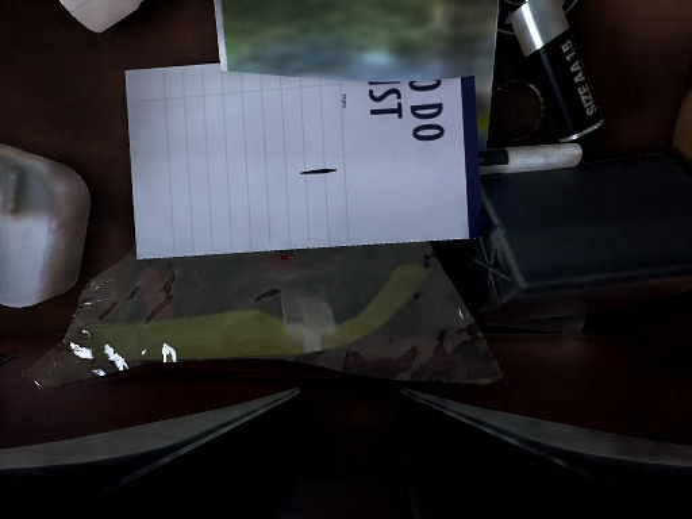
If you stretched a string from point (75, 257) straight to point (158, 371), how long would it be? 6.2 cm.
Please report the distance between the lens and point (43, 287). 11.9 cm.
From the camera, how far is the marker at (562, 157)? 11.3 cm.
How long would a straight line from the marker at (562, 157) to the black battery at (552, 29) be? 4.2 cm.
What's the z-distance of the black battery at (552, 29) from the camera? 10.1 cm.
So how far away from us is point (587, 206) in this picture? 10.6 cm.
